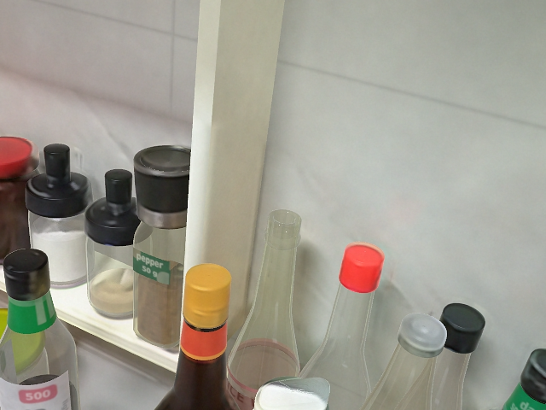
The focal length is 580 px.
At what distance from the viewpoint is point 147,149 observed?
48.0cm

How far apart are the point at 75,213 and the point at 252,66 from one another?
0.25 meters

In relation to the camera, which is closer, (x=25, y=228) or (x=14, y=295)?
(x=14, y=295)

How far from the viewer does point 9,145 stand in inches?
23.47

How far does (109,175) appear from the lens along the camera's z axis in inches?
20.43

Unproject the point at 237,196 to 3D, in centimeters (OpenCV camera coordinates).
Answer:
(-2.9, -0.7, 48.2)

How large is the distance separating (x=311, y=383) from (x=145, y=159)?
0.22 metres

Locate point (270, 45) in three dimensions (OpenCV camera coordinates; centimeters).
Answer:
(-0.2, -12.2, 44.6)

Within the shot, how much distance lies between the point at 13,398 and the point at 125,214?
17.5 cm

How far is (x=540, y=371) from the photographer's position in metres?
0.39

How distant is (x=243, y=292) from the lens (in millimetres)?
570

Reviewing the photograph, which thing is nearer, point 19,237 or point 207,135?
point 207,135

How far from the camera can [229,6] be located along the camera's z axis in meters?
0.37

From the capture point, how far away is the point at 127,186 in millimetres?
522

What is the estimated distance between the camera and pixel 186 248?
0.46m

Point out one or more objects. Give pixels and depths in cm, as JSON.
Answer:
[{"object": "clear bottle", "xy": [418, 357], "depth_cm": 36.1}]

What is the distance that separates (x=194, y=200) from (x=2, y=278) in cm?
28.9
